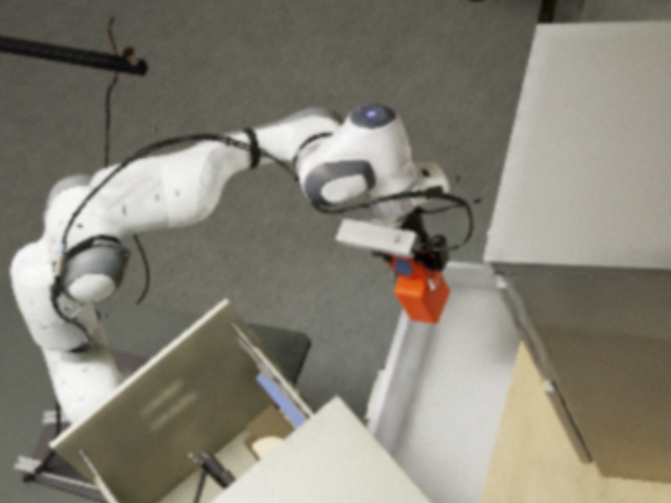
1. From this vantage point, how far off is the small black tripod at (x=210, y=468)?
7.2 feet
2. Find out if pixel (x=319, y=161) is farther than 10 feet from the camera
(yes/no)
No
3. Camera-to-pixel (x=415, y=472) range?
8.7 feet
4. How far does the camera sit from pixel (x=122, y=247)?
7.3 feet
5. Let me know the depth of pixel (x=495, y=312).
9.1 feet
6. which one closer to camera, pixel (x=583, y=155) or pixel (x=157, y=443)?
Pixel (x=583, y=155)
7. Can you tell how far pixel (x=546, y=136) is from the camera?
6.3 feet
